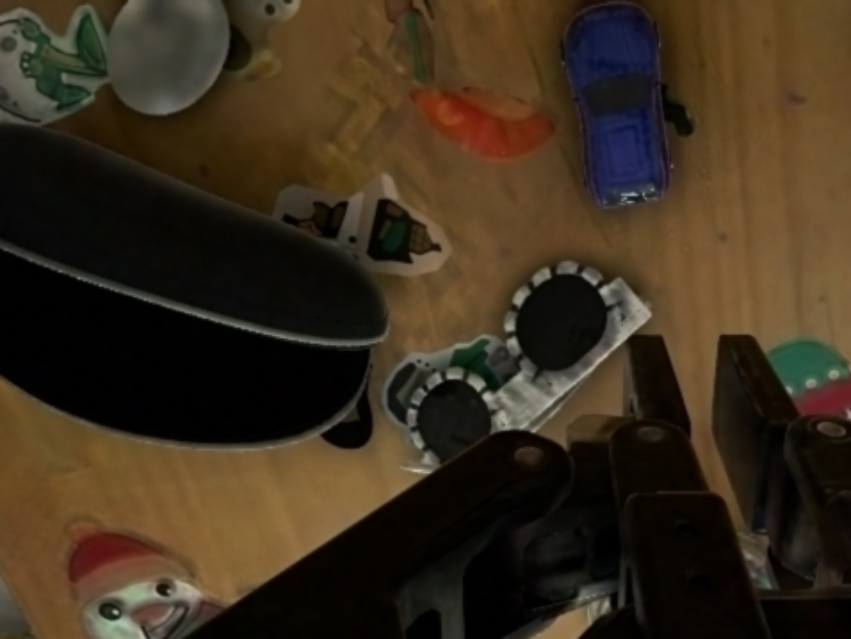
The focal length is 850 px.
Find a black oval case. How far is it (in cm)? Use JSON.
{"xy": [88, 310], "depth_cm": 34.6}
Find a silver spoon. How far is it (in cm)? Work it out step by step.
Pixel: (162, 52)
Opposite edges: (106, 57), (226, 57)
Size in pixels = 226 - 106 = 120 px
True size ~ 3.9 cm
Distance from the camera = focal length * true size / size in pixels = 850 * 3.9 / 120 = 27.6 cm
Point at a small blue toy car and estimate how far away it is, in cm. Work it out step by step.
Pixel: (634, 161)
Opposite edges: (578, 111), (660, 97)
Size in pixels = sqrt((660 - 578)**2 + (111 - 97)**2) = 83 px
True size ~ 2.8 cm
Distance from the camera = focal length * true size / size in pixels = 850 * 2.8 / 83 = 28.7 cm
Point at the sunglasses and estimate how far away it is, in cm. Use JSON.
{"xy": [538, 326], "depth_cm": 33.4}
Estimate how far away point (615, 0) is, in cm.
29.6
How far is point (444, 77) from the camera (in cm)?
30.7
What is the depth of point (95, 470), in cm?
38.2
